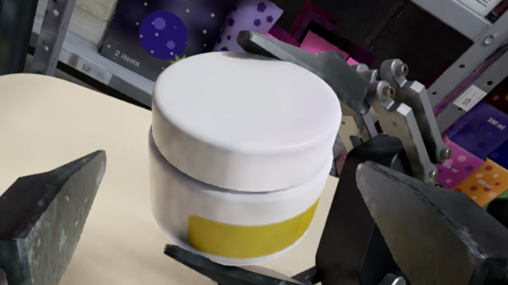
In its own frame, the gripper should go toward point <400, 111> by 3 inches right and 0 inches up.
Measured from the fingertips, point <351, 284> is 3 inches away.
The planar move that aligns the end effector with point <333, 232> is 2 inches right and 2 inches down.
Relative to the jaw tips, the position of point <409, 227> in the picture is lower.
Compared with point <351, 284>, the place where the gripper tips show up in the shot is higher.
